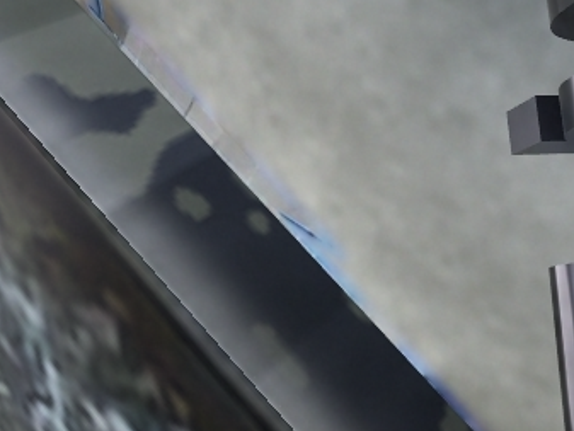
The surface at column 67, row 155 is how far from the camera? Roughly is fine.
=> 4 inches from the camera.
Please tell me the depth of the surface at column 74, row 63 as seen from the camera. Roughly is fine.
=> Depth: 5 inches.
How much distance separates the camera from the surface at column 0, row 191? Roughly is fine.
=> That's 5 inches.
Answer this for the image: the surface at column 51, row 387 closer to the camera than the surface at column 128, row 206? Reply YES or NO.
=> NO
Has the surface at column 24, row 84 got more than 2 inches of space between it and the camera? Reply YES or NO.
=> YES
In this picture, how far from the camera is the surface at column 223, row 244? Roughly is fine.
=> That's 5 inches.
